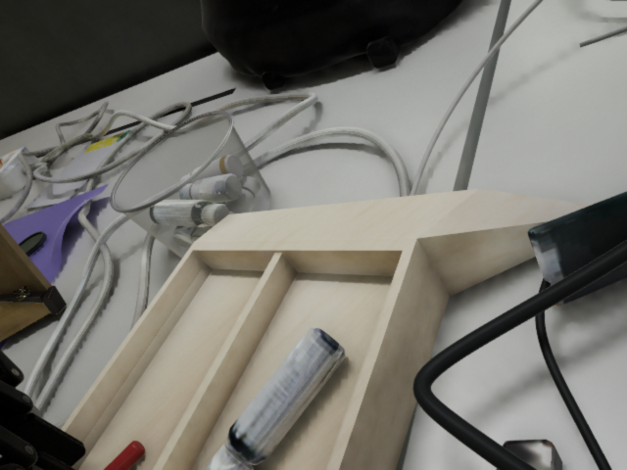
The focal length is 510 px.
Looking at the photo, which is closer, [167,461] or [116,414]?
[167,461]

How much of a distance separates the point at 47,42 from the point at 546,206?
99.8 centimetres

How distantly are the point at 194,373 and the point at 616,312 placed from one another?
0.731 feet

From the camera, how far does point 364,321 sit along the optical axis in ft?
0.846

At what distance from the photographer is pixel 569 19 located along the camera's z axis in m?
0.398

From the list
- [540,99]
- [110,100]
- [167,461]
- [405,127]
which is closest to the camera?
[167,461]

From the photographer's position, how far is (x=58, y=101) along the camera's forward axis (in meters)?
1.089

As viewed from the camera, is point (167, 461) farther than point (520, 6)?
No

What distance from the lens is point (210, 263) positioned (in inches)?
14.34

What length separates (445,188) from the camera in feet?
1.101

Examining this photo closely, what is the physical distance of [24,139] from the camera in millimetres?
1140

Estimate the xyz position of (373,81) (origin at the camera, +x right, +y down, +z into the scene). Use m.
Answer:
(0.058, -0.147, 0.491)

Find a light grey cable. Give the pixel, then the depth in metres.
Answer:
(24, 162), 0.768 metres

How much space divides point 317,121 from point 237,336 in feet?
0.896

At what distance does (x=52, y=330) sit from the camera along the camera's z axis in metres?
0.471

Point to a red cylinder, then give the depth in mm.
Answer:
[131, 457], 274 mm

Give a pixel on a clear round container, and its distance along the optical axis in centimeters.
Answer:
(200,137), 45.1 centimeters

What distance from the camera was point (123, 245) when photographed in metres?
0.519

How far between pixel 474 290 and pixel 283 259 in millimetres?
109

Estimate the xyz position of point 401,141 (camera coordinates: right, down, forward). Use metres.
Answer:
(0.068, -0.073, 0.398)
